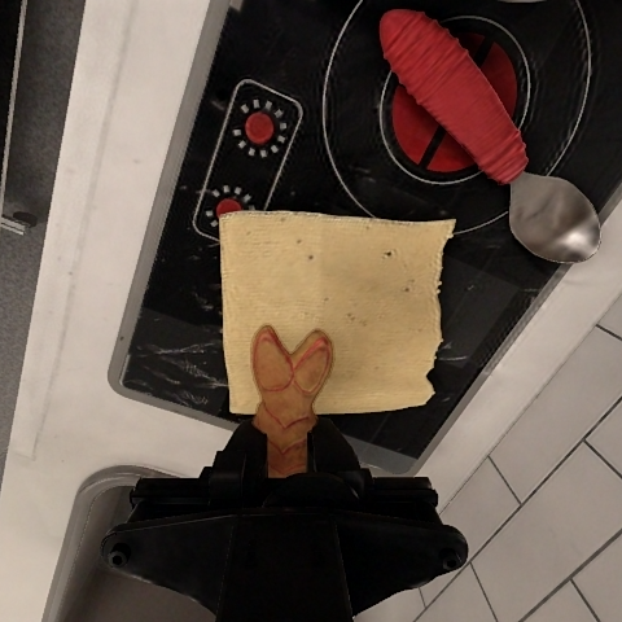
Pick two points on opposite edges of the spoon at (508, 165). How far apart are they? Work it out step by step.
Real size ≈ 13.6 cm
Opposite edges: (385, 12), (585, 260)
Apparent size = √((585 - 385)² + (260 - 12)²) = 319 px
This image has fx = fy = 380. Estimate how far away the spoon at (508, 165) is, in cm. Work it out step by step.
Distance from the camera = focal length · real size / apparent size = 380 · 13.6 / 319 = 16.2 cm
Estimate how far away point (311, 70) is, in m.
0.151
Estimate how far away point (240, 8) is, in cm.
14.2
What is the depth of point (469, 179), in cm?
16.8
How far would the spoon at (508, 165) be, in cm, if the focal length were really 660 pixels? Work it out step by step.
Distance from the camera = focal length · real size / apparent size = 660 · 13.6 / 319 = 28.1 cm
